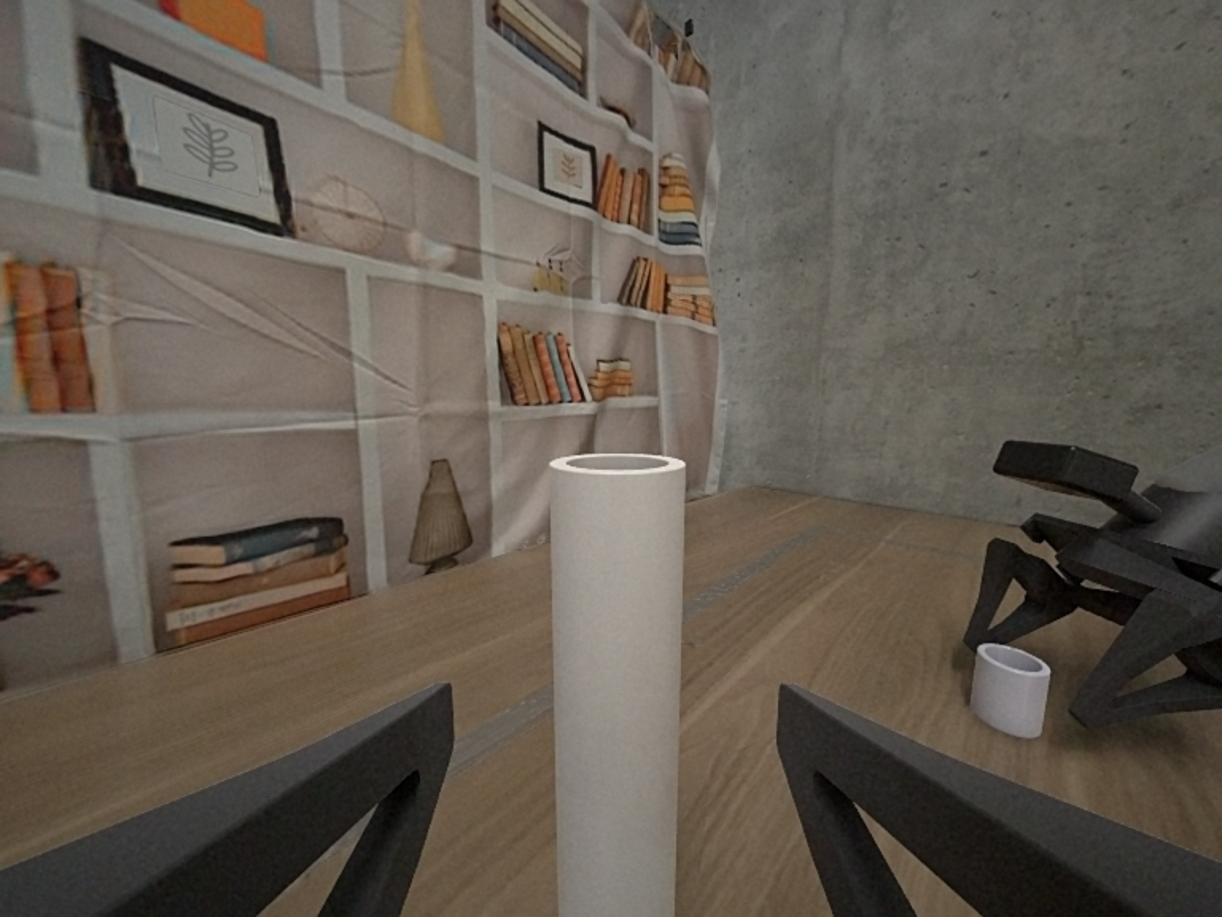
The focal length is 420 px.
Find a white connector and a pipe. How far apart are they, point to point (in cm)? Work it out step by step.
White connector: at (1000, 691), depth ≈ 25.5 cm
Pipe: at (627, 739), depth ≈ 7.4 cm
Difference in the image plane ≈ 25.3 cm
Depth difference = 25.5 − 7.4 = 18.1 cm
Distance = √(difference in the image plane² + depth difference²) = √(25.3² + 18.1²) = 31.1 cm
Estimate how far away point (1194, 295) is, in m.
0.534
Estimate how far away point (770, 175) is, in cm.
88.8
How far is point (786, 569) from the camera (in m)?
0.507
